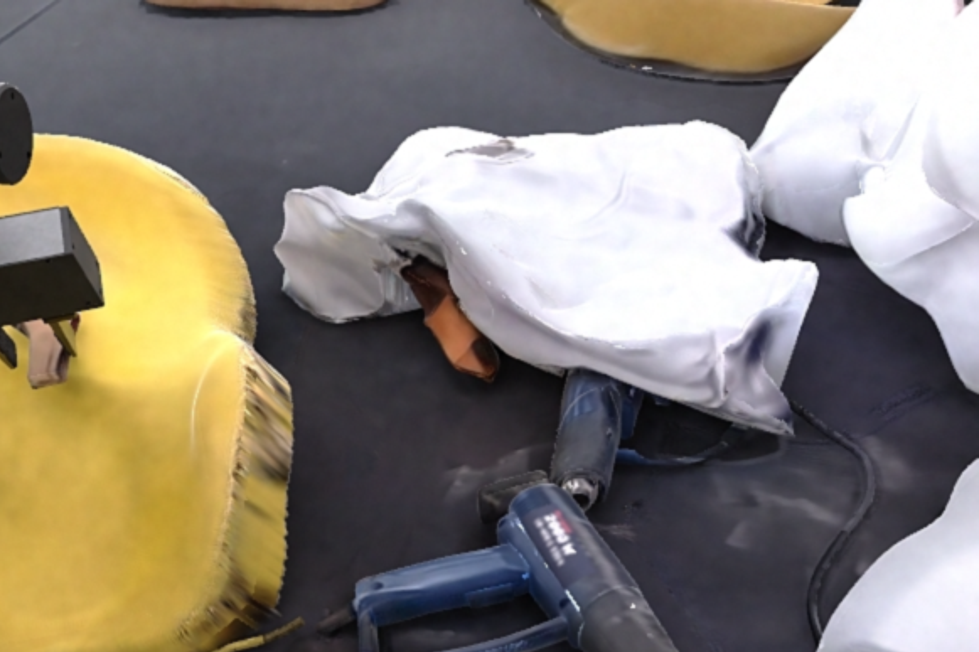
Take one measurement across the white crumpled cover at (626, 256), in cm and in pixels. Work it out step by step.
Actual size ~ 54.2 cm
Edge pixels: (286, 195), (813, 291)
Size in the image = sqrt((813 - 286)**2 + (291 - 195)**2) = 536 px
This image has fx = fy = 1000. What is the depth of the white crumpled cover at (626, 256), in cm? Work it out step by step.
Depth = focal length * actual size / size in the image = 1000 * 54.2 / 536 = 101.1 cm
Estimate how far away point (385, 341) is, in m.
1.126
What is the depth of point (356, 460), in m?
0.976
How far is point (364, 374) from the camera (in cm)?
107.9
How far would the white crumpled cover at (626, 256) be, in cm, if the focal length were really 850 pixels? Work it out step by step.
Depth = focal length * actual size / size in the image = 850 * 54.2 / 536 = 86.0 cm
